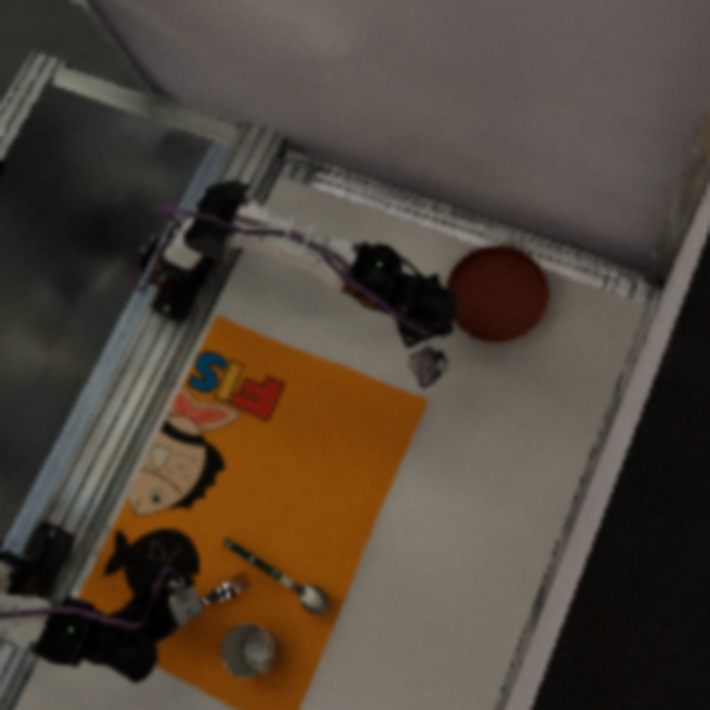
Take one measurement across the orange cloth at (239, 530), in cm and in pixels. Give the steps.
True size ≈ 57.4 cm
Edges: (178, 679), (313, 354)
Size in pixels = √((313 − 178)² + (679 − 354)²) = 352 px
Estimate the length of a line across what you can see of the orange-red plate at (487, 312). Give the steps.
True size ≈ 17.2 cm
Edges: (491, 245), (507, 340)
Size in pixels = √((507 − 491)² + (340 − 245)²) = 96 px
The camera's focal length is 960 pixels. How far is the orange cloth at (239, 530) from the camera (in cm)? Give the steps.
Depth = focal length × true size / size in pixels = 960 × 57.4 / 352 = 156.5 cm
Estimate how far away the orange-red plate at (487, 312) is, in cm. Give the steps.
Depth = focal length × true size / size in pixels = 960 × 17.2 / 96 = 172.0 cm
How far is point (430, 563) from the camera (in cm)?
152.8
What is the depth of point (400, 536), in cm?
155.2
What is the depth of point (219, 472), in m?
1.644
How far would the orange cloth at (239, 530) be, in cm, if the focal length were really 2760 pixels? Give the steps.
Depth = focal length × true size / size in pixels = 2760 × 57.4 / 352 = 450.1 cm
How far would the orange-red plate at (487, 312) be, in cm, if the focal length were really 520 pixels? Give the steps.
Depth = focal length × true size / size in pixels = 520 × 17.2 / 96 = 93.2 cm
